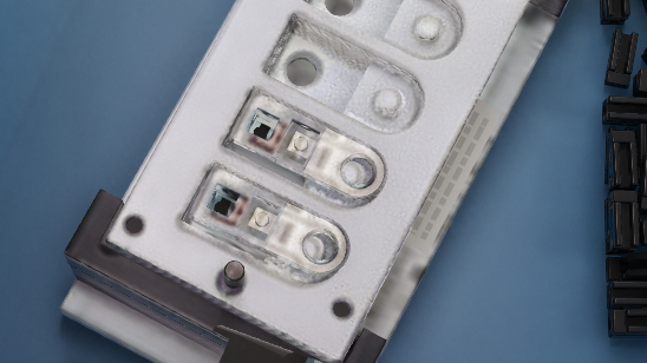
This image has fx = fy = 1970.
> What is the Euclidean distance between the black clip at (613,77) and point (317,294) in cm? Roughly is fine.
approximately 13 cm
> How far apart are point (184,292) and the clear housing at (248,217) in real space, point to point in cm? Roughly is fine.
approximately 3 cm
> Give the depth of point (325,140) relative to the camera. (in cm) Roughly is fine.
approximately 57 cm
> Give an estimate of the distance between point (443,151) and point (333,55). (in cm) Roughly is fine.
approximately 5 cm
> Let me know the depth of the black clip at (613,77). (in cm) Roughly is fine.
approximately 63 cm
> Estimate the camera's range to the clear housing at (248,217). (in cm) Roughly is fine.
approximately 57 cm
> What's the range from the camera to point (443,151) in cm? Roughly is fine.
approximately 57 cm
